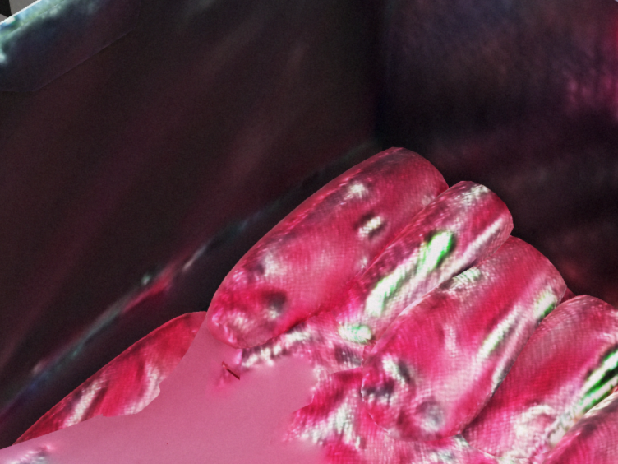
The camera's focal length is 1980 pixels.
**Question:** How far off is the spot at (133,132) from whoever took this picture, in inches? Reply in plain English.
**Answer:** Its depth is about 25.6 in.

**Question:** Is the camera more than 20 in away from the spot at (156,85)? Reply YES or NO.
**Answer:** YES.

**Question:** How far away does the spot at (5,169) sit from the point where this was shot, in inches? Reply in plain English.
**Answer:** Close to 24.0 in.

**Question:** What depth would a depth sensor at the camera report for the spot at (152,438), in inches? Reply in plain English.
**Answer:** I'd estimate 26.1 in.

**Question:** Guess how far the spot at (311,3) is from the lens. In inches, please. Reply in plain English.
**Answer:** It's 26.8 in away.

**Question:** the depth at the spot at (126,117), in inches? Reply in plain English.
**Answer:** It's roughly 25.3 in from the lens.

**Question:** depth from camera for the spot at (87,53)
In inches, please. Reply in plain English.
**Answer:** Depth: 24.2 in.

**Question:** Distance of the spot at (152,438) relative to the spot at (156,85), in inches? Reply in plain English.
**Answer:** 4.6 in or so.

